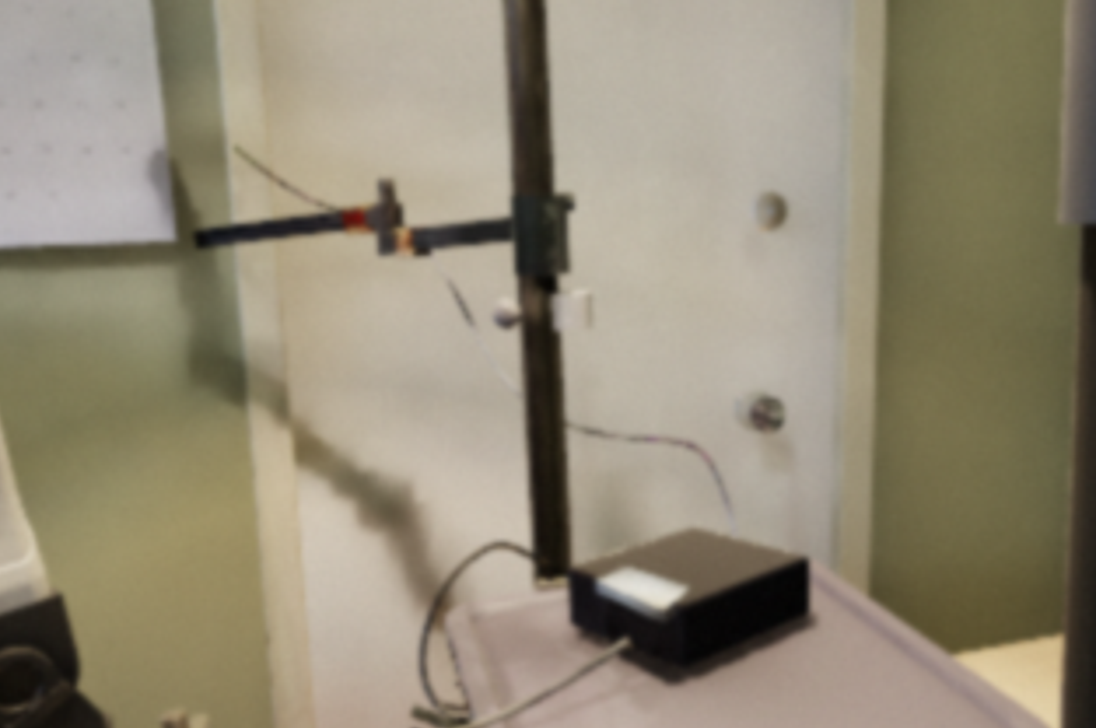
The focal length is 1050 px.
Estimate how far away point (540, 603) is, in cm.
79.8
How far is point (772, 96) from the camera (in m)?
1.550
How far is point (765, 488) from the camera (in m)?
1.659
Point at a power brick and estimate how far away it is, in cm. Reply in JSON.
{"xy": [754, 589], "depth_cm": 70.2}
